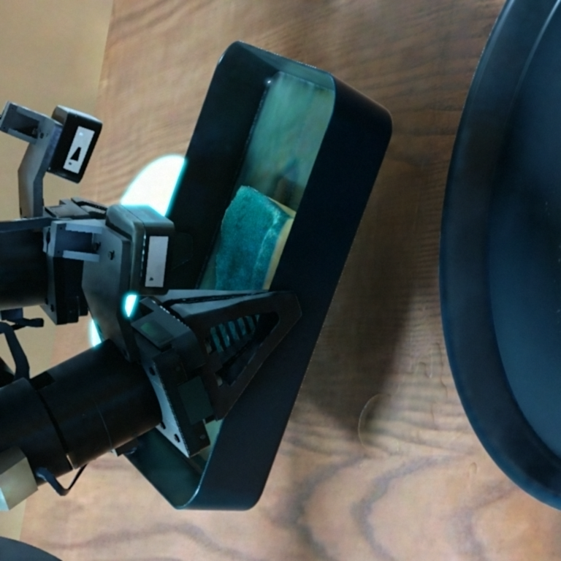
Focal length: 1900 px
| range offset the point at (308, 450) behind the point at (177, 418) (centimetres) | 21.6 |
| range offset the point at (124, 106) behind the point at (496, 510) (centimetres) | 63.9 |
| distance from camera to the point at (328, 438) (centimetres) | 120.3 |
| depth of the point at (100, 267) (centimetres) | 101.6 |
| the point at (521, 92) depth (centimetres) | 108.2 |
